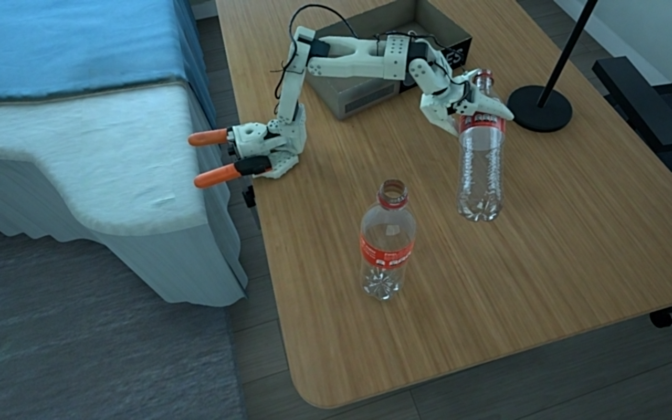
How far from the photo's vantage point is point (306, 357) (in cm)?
57.1

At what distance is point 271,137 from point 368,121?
20.2cm

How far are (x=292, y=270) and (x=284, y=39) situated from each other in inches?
22.78

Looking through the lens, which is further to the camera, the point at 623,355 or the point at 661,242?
the point at 623,355

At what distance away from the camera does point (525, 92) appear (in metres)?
0.813

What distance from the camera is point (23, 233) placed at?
1.571m

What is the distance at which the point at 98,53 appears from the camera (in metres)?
1.262

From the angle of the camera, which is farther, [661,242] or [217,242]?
[217,242]

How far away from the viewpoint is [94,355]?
4.309 feet

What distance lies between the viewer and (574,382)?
1.222 meters

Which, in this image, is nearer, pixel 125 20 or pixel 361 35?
pixel 361 35

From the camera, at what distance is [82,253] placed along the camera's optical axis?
1.513 m

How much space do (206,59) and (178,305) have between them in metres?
1.292

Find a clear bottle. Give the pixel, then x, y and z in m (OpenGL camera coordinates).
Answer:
[477, 132], at (0.199, 0.109, -0.585)

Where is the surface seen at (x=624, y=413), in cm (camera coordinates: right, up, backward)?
(81.3, -57.5, -117.3)

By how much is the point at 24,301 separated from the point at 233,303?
721mm

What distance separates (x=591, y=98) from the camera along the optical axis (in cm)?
81.6

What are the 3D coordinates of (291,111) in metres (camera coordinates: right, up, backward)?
(-0.068, 0.150, -0.631)
